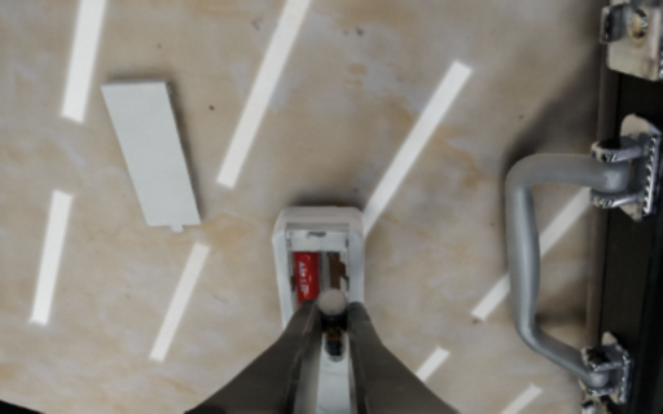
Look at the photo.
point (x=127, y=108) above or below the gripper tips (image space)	above
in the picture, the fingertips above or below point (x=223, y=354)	above
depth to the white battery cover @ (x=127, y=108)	0.146 m
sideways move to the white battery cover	left 0.076 m
